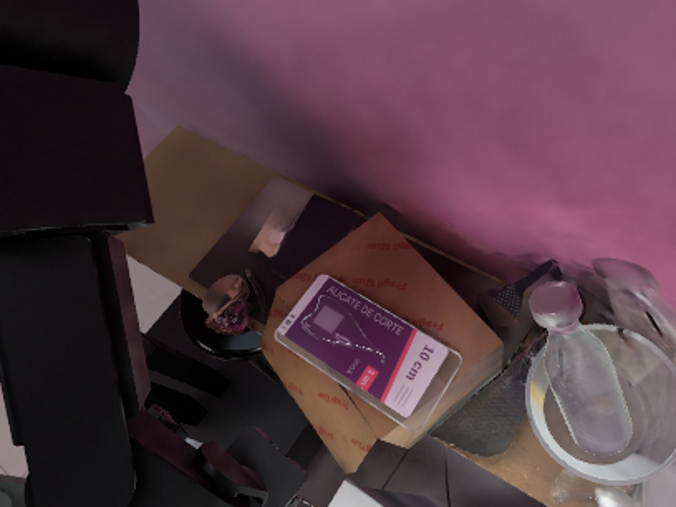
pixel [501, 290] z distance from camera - 55.3 cm
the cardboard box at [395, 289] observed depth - 56.8 cm
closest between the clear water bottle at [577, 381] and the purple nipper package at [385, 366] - the clear water bottle
